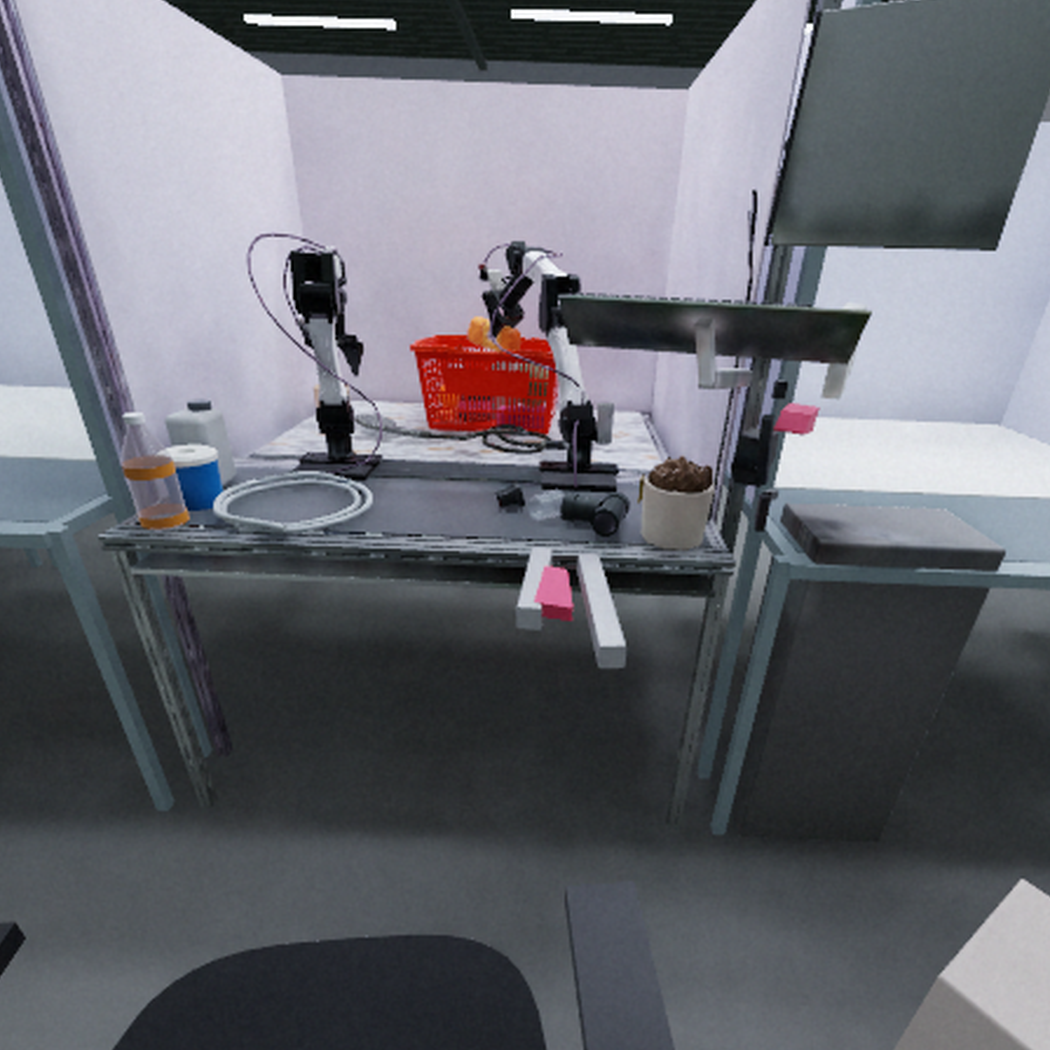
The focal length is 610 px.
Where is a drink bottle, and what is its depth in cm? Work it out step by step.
Position in the image: (153, 476)
Opposite edges: (136, 424), (166, 529)
Size in the image = sqrt((166 - 136)**2 + (529 - 424)**2) = 109 px
Physical size ~ 19.5 cm
Distance = focal length * physical size / size in the image = 610 * 19.5 / 109 = 109.1 cm
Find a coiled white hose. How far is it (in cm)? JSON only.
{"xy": [289, 483], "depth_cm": 142.5}
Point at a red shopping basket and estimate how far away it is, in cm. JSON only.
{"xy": [427, 350], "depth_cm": 176.8}
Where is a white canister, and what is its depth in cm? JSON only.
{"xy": [205, 425], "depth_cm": 132.4}
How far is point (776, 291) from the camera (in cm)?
111.4
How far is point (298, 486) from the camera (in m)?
1.438
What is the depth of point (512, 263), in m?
1.643
